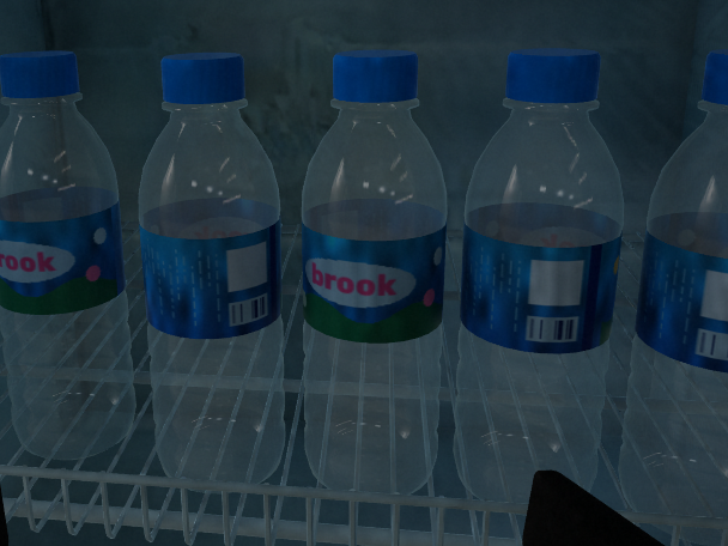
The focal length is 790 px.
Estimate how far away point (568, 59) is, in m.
0.258
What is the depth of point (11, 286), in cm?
31.8
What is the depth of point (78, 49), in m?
0.675
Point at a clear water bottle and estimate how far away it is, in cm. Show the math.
Pixel: (355, 429)
Edge pixels: (303, 296), (442, 296)
Apparent size = 442 - 303 = 139 px
Actual size ~ 5.2 cm
Depth = focal length * actual size / apparent size = 790 * 5.2 / 139 = 29.6 cm
